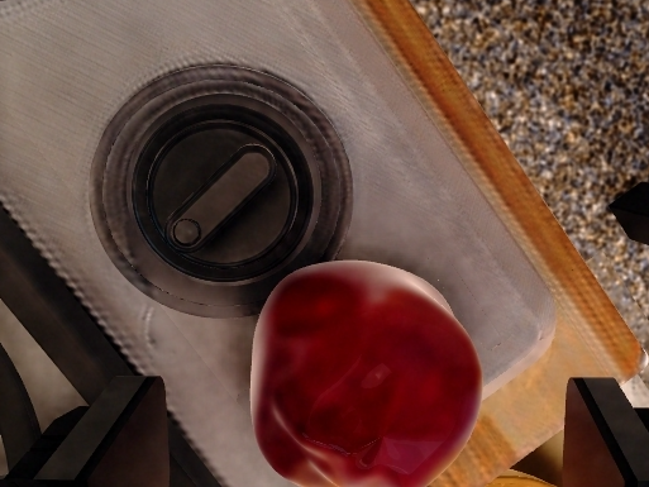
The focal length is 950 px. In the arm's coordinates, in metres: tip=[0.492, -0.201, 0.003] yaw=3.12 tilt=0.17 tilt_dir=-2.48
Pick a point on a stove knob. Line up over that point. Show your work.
Stove knob: pixel (197, 213)
Spot straight below the gripper: (346, 372)
Offset right in the picture ≈ -0.027 m
Offset up in the picture ≈ 0.034 m
Picture right, in the arm's axes = (cos(yaw), sin(yaw)) = (cos(3.12), sin(3.12)) = (-1.000, 0.022)
Picture up, in the arm's axes = (-sin(yaw), cos(yaw)) = (-0.022, -1.000)
Move = offset right × picture right + offset up × picture up = -0.027 × (-1.000, 0.022) + 0.034 × (-0.022, -1.000) = (0.026, -0.035) m
Goal = tip + move = (0.492, -0.201) + (0.026, -0.035) = (0.518, -0.236) m
Distance to move = √(0.026² + (-0.035)²) = 0.044 m
Already lined up (within 0.02 m)? 0.044 ≥ 0.02, so no
